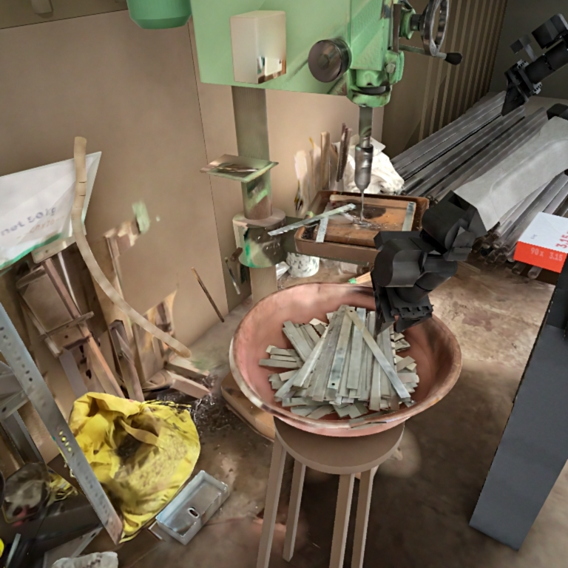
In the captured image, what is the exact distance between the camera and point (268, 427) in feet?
5.446

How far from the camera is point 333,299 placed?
113.5 centimetres

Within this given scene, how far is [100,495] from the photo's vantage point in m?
1.261

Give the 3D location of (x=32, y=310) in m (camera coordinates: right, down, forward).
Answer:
(-0.741, 0.080, 1.383)

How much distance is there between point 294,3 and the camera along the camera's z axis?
3.319 feet

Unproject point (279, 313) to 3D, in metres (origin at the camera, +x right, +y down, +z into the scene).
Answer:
(-0.011, 0.070, 1.098)

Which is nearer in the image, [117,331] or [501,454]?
[501,454]

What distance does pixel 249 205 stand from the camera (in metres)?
1.425

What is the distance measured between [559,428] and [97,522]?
47.39 inches

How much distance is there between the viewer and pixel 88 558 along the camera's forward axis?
1043mm

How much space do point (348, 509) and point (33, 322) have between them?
1040mm

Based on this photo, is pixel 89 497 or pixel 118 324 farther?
pixel 118 324

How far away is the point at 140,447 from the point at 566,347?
1210mm

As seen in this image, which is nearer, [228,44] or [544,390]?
[544,390]

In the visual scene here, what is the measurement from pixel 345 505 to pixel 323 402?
0.678 feet

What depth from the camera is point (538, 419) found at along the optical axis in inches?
42.12

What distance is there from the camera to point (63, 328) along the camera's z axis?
1426 mm
